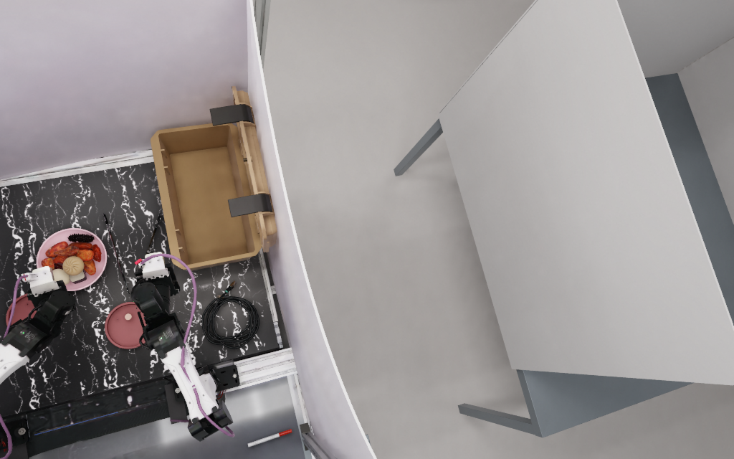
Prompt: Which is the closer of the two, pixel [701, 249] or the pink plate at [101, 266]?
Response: Pixel [701, 249]

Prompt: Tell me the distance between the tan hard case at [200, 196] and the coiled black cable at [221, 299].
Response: 1.2 feet

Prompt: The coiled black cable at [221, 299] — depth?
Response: 5.8 feet

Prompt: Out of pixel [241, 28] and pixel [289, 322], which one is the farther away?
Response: Pixel [289, 322]

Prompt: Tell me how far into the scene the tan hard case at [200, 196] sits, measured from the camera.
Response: 6.0 feet

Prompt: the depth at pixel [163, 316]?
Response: 4.2 feet

